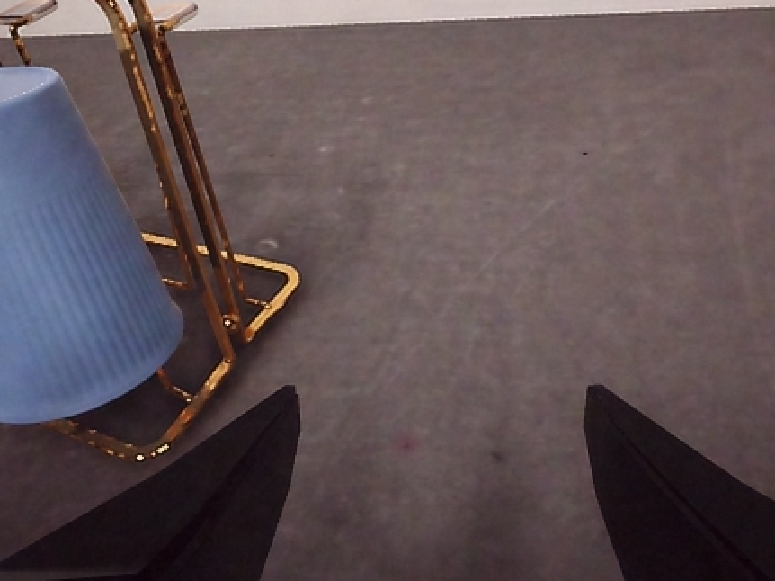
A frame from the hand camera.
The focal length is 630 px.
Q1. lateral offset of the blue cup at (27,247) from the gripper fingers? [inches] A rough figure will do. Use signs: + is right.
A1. -5

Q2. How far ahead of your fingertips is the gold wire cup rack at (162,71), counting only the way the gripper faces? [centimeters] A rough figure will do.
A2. 12

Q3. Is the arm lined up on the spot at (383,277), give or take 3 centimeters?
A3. No.

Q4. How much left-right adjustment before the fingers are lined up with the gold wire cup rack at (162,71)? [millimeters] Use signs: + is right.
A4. -99

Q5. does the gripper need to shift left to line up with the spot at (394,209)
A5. Yes.

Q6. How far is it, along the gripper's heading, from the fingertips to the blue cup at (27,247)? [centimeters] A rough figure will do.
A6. 8

